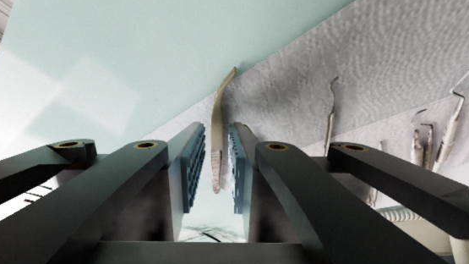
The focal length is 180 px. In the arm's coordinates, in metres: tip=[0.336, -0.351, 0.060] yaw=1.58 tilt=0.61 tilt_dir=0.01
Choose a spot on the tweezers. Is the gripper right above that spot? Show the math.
Tweezers: pixel (216, 182)
Going straight down, the gripper lands at: (217, 127)
Error right in the image ≈ -0.001 m
Error up in the image ≈ -0.085 m
Image right, in the arm's axes = (cos(yaw), sin(yaw)) = (cos(1.58), sin(1.58)) = (-0.009, 1.000)
Image up, in the arm's axes = (-sin(yaw), cos(yaw)) = (-1.000, -0.009)
Move = error right × image right + error up × image up = -0.001 × (-0.009, 1.000) + (-0.085) × (-1.000, -0.009) = (0.085, 0.000) m
Target = tip + move = (0.336, -0.351) + (0.085, 0.000) = (0.421, -0.351) m
Distance to move = √(0.085² + 0.000²) = 0.085 m
Lined up (within 0.02 m)? 0.085 ≥ 0.02, so no
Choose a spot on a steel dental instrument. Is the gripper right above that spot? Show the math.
Steel dental instrument: pixel (416, 151)
Going straight down, the gripper lands at: (217, 127)
Error right in the image ≈ 0.156 m
Error up in the image ≈ -0.023 m
Image right, in the arm's axes = (cos(yaw), sin(yaw)) = (cos(1.58), sin(1.58)) = (-0.009, 1.000)
Image up, in the arm's axes = (-sin(yaw), cos(yaw)) = (-1.000, -0.009)
Move = error right × image right + error up × image up = 0.156 × (-0.009, 1.000) + (-0.023) × (-1.000, -0.009) = (0.022, 0.156) m
Target = tip + move = (0.336, -0.351) + (0.022, 0.156) = (0.358, -0.195) m
Distance to move = √(0.022² + 0.156²) = 0.158 m
Lined up (within 0.02 m)? 0.158 ≥ 0.02, so no
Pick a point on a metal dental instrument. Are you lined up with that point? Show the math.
Metal dental instrument: pixel (329, 129)
Going straight down, the gripper lands at: (217, 127)
Error right in the image ≈ 0.079 m
Error up in the image ≈ -0.002 m
Image right, in the arm's axes = (cos(yaw), sin(yaw)) = (cos(1.58), sin(1.58)) = (-0.009, 1.000)
Image up, in the arm's axes = (-sin(yaw), cos(yaw)) = (-1.000, -0.009)
Move = error right × image right + error up × image up = 0.079 × (-0.009, 1.000) + (-0.002) × (-1.000, -0.009) = (0.001, 0.079) m
Target = tip + move = (0.336, -0.351) + (0.001, 0.079) = (0.337, -0.272) m
Distance to move = √(0.001² + 0.079²) = 0.079 m
Lined up (within 0.02 m)? 0.079 ≥ 0.02, so no
